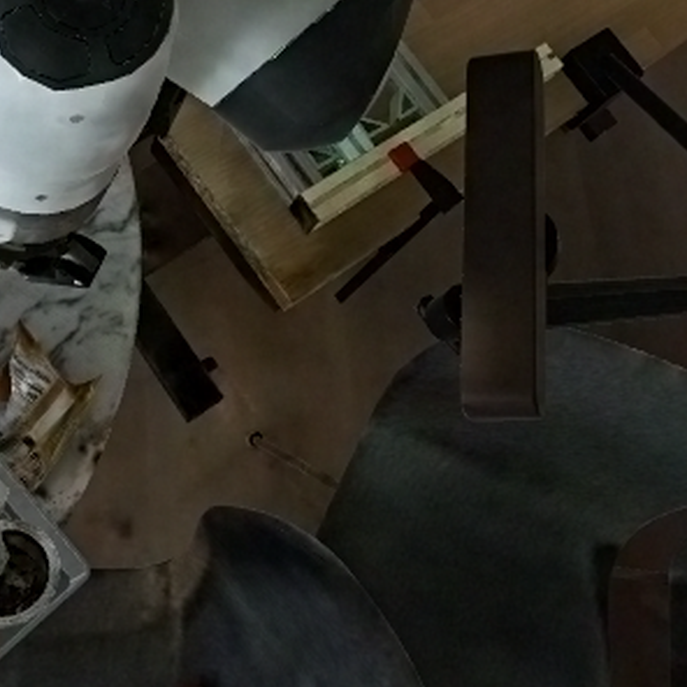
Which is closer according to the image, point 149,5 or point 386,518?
point 149,5

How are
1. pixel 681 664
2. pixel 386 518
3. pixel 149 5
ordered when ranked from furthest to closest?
pixel 681 664 → pixel 386 518 → pixel 149 5

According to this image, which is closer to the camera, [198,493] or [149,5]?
[149,5]

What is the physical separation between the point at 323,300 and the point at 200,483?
0.41 metres

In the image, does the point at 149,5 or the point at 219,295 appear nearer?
the point at 149,5

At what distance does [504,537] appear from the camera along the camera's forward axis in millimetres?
1418

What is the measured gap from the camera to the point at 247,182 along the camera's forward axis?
3.730ft

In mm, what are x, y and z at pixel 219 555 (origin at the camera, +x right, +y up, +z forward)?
(-136, -229, 1138)

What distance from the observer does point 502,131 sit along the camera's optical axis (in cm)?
47.0

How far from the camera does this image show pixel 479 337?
44.8 cm

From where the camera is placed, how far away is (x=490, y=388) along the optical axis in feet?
1.45

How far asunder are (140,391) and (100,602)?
1.907 feet

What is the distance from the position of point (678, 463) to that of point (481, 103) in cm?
89.6

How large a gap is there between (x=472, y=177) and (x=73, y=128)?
0.18m

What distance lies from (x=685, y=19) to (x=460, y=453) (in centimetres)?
68.0

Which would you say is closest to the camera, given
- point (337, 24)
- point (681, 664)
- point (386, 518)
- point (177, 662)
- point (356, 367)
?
point (337, 24)

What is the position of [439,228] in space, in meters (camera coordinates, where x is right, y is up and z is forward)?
(0.191, 0.229, 2.058)

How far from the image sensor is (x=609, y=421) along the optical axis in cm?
122.8

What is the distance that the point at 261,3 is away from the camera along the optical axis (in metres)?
0.43

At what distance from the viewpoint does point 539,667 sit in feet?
4.54

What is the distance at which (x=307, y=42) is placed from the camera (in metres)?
0.44

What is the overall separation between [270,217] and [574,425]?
0.44 m

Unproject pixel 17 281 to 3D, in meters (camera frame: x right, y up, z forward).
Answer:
(-0.319, 0.060, 0.992)
